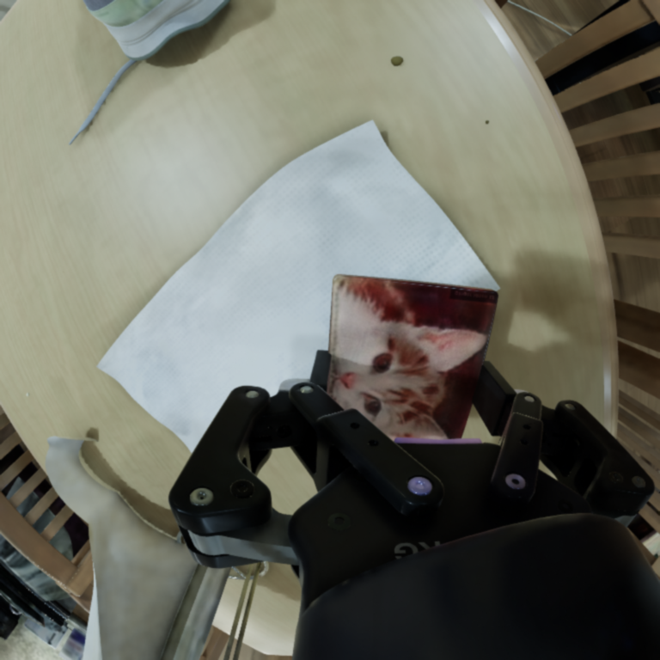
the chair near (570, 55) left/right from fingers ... right by 19.7 cm
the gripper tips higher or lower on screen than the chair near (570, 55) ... lower
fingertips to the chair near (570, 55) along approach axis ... 12.7 cm
